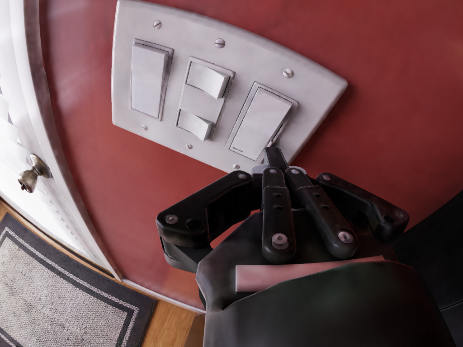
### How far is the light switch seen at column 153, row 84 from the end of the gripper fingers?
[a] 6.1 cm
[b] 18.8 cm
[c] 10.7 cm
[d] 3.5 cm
c

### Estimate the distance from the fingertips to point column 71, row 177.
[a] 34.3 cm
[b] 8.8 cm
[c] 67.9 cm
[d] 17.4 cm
a

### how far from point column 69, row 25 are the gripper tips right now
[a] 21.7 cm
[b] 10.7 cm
a

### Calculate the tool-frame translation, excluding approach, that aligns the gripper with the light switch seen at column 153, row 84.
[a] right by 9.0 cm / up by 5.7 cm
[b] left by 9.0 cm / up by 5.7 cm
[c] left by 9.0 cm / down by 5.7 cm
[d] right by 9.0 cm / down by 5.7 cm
b

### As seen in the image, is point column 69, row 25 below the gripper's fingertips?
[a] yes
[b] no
b

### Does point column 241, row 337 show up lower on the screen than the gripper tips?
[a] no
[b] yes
b

